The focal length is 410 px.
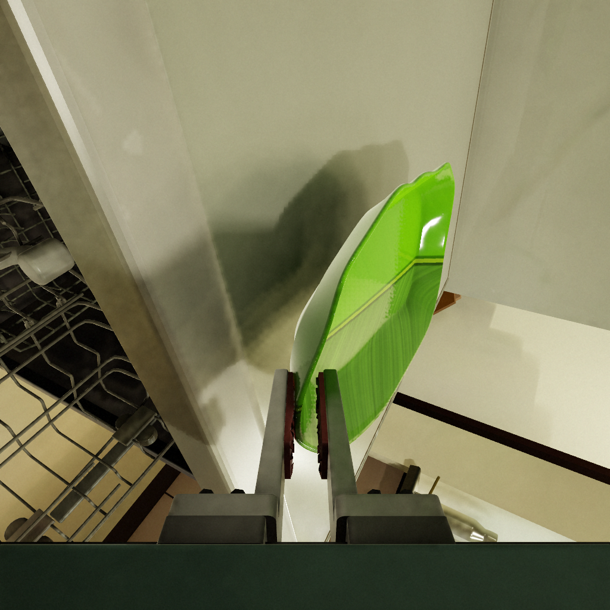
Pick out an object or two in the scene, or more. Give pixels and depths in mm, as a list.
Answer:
- green leaf plate (369,317): 260 mm

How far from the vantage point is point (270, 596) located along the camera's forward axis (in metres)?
0.077

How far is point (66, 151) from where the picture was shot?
0.104m

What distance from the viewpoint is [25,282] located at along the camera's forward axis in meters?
0.410

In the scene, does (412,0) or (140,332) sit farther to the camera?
(412,0)

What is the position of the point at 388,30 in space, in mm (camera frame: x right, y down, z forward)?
(51, -166, 246)

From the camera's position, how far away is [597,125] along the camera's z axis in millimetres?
539

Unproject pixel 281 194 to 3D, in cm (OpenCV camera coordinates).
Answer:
(-1.1, -5.1, 18.8)

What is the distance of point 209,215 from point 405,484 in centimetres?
134.3

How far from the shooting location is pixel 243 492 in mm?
103

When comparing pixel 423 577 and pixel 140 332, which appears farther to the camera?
pixel 140 332

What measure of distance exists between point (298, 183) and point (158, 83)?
9.2cm

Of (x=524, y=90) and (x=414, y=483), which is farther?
(x=414, y=483)

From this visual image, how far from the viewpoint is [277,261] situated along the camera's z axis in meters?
0.200

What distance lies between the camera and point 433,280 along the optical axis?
0.347 metres

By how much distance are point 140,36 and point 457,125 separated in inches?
18.33

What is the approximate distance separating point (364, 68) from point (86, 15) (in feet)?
0.568

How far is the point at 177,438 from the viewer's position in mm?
209
